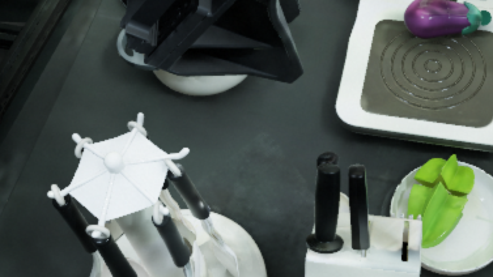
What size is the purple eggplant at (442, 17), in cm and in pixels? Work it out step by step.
Physical size ≈ 8.1 cm
Edges: (404, 17), (491, 17)
Apparent size = 491 - 404 = 87 px
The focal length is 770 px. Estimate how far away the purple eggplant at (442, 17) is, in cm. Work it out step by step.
Distance = focal length × physical size / apparent size = 770 × 8.1 / 87 = 71.7 cm
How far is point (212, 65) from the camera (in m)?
0.379
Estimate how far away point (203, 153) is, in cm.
68.6
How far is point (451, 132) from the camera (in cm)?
65.0
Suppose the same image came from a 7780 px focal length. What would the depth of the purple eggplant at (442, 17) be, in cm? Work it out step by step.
Distance = focal length × physical size / apparent size = 7780 × 8.1 / 87 = 724.3 cm
